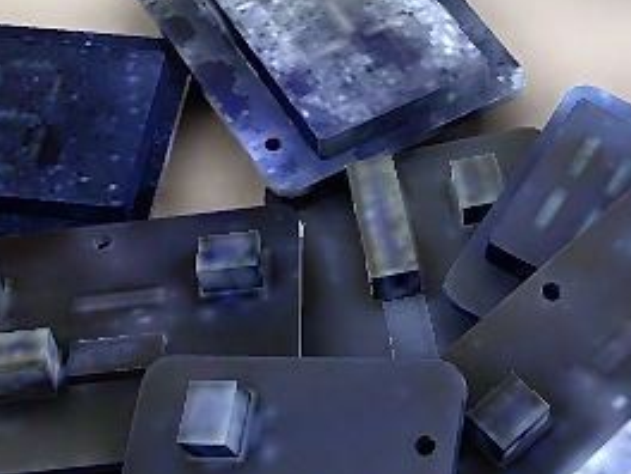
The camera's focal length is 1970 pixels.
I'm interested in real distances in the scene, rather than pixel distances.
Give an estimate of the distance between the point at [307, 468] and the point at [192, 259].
3.7 cm

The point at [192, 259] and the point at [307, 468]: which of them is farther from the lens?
the point at [192, 259]

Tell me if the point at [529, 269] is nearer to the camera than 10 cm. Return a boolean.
false

